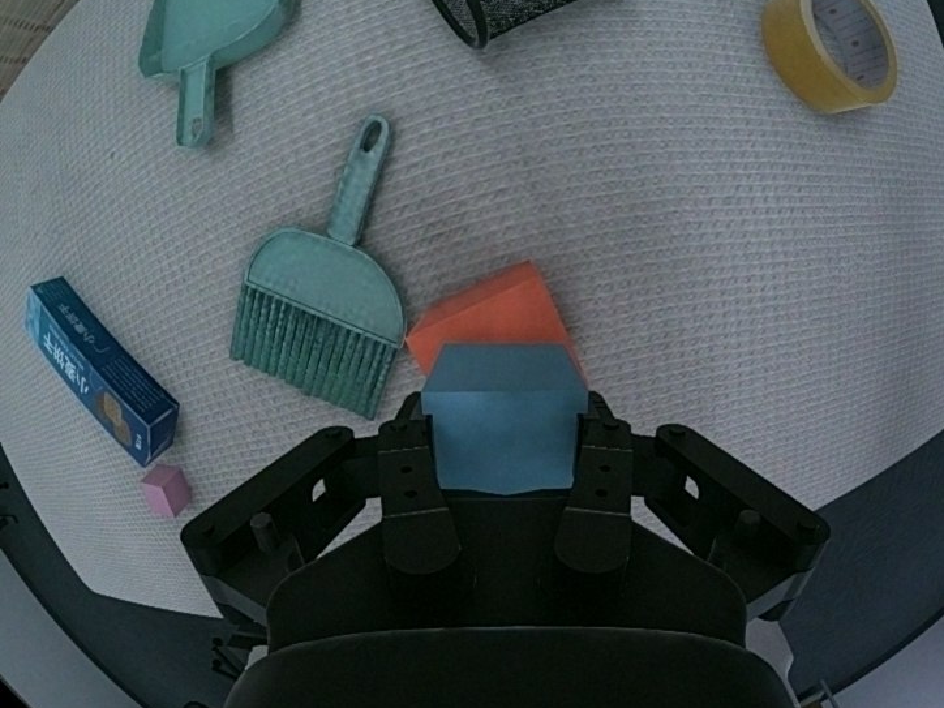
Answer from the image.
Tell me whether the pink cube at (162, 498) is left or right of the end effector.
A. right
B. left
B.
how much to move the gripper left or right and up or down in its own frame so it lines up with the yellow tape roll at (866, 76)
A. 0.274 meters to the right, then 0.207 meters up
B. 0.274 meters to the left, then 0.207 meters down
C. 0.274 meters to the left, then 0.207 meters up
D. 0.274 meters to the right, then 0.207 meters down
A.
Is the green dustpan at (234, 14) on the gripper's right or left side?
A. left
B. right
A.
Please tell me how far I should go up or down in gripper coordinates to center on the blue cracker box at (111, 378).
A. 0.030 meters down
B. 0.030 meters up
A.
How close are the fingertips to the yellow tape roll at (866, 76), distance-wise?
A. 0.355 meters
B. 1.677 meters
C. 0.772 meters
A.
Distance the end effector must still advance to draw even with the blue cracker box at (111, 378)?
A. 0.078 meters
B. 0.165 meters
A.
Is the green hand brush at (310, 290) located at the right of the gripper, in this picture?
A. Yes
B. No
B.
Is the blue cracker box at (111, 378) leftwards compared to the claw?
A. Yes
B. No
A.
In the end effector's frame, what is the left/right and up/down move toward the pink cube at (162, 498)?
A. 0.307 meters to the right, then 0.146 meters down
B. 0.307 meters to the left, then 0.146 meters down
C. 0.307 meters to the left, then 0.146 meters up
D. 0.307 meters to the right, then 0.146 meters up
B.
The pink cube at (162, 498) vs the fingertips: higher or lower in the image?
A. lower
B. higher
A.
